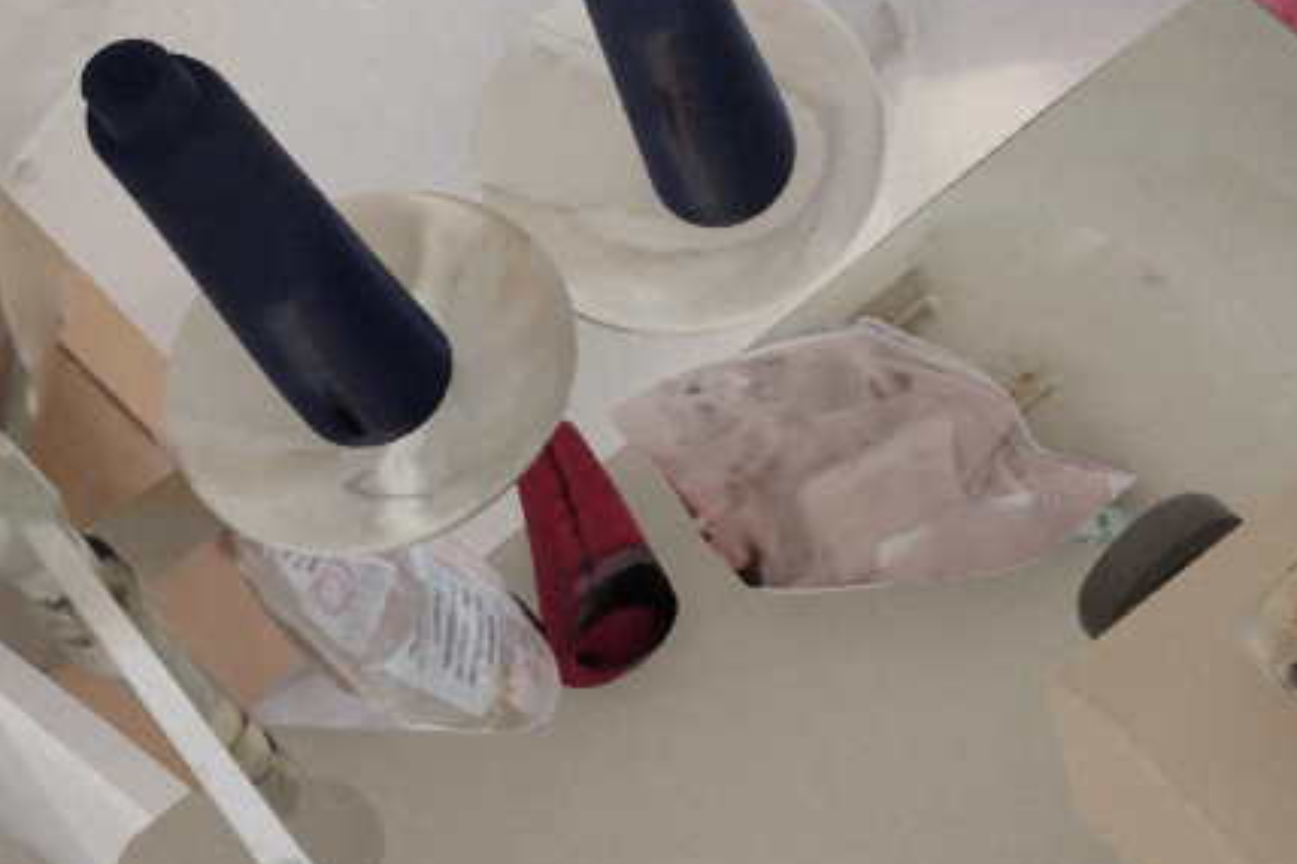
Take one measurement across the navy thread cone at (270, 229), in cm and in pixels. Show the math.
Real span: about 4.2 cm
Opposite edges: (200, 290), (317, 189)
Span in the image = sqrt((317 - 200)^2 + (290 - 189)^2) = 155 px
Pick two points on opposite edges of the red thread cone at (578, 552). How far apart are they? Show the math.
Real span: about 4.3 cm
Opposite edges: (533, 567), (642, 533)
Span in the image = sqrt((642 - 533)^2 + (567 - 533)^2) = 114 px
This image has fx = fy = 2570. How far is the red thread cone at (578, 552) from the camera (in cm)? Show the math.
Distance from the camera = focal length * real span / span in the image = 2570 * 4.3 / 114 = 96.9 cm
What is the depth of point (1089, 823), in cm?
86.8
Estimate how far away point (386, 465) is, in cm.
71.9
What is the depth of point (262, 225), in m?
0.643
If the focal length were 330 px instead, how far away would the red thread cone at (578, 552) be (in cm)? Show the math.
Distance from the camera = focal length * real span / span in the image = 330 * 4.3 / 114 = 12.4 cm
